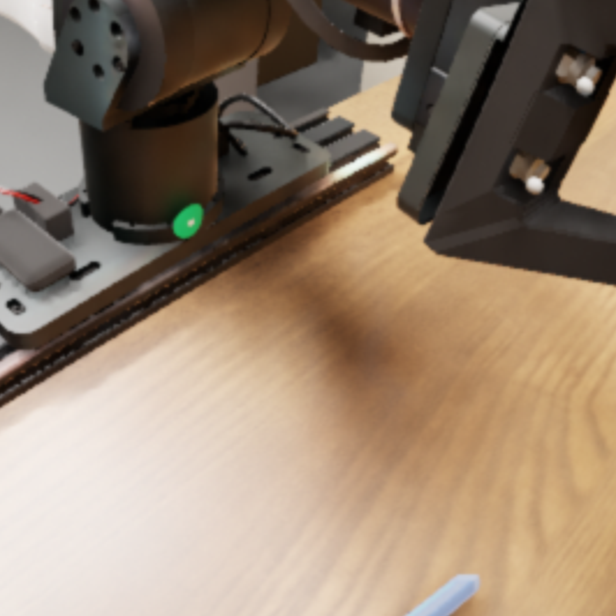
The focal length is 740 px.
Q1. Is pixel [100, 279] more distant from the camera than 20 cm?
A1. Yes.

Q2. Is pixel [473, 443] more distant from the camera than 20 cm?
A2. Yes.

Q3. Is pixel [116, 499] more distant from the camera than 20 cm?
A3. Yes.

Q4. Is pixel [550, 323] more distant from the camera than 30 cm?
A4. Yes.

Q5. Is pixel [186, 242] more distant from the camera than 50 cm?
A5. No.

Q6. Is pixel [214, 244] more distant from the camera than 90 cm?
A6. No.

